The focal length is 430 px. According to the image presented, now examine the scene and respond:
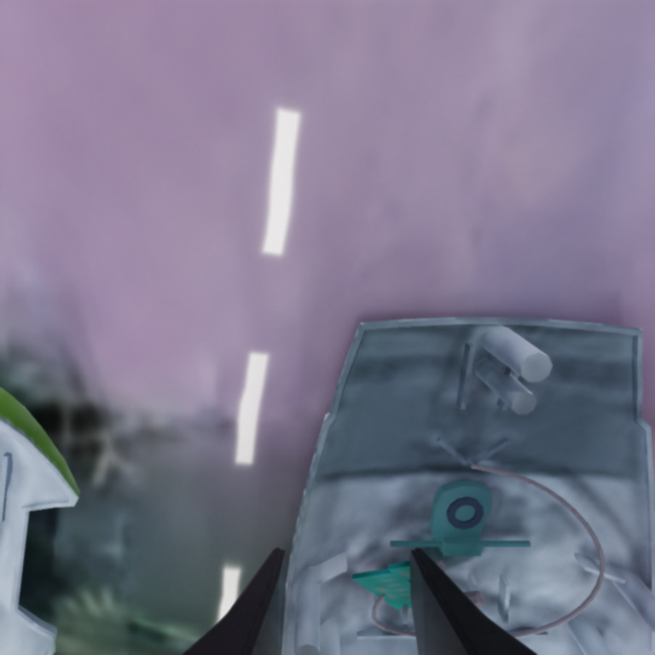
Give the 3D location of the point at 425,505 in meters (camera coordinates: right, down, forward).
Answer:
(0.026, 0.048, 0.114)

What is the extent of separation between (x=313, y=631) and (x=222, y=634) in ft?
0.113

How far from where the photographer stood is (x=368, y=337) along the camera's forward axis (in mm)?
93

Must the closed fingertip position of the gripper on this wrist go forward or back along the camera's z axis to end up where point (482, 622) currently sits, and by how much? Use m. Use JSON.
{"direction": "back", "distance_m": 0.029}

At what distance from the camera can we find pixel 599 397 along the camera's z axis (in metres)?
0.101

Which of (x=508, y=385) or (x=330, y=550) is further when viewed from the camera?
(x=330, y=550)

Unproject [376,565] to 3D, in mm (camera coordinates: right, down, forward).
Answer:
(14, 66, 117)

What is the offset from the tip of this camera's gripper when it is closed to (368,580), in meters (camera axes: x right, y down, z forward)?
(0.006, 0.009, 0.013)

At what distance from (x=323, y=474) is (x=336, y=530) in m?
0.019

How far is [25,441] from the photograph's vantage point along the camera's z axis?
85mm

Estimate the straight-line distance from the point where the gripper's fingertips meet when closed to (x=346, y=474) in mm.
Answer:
22

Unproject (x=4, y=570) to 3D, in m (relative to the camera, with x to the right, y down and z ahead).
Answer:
(-0.082, 0.062, 0.108)

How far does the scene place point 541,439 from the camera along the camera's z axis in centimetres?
10.7

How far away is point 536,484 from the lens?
10.8 centimetres

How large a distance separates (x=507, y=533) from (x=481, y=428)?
0.035 metres

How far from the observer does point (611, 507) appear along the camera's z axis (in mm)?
108

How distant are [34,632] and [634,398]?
0.531ft

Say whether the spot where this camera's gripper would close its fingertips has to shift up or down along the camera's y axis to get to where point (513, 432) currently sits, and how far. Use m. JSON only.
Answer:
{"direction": "up", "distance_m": 0.030}

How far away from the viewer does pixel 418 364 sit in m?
0.098

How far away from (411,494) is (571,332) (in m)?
0.057

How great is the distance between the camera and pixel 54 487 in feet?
0.327

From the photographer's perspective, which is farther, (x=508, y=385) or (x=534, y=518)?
(x=534, y=518)

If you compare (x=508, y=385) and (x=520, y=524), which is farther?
(x=520, y=524)

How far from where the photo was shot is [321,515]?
0.104 metres

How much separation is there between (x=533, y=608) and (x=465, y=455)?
5.4cm
